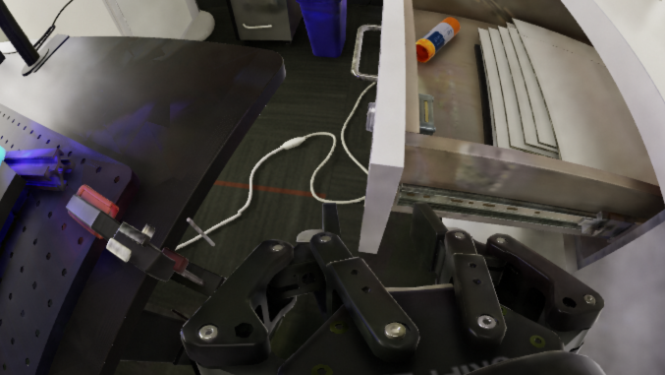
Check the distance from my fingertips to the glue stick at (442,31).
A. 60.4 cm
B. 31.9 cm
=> B. 31.9 cm
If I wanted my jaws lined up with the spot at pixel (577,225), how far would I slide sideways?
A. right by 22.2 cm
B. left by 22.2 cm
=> A. right by 22.2 cm
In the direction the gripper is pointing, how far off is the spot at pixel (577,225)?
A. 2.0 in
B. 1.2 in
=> A. 2.0 in
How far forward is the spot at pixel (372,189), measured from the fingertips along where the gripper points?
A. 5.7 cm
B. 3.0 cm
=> B. 3.0 cm
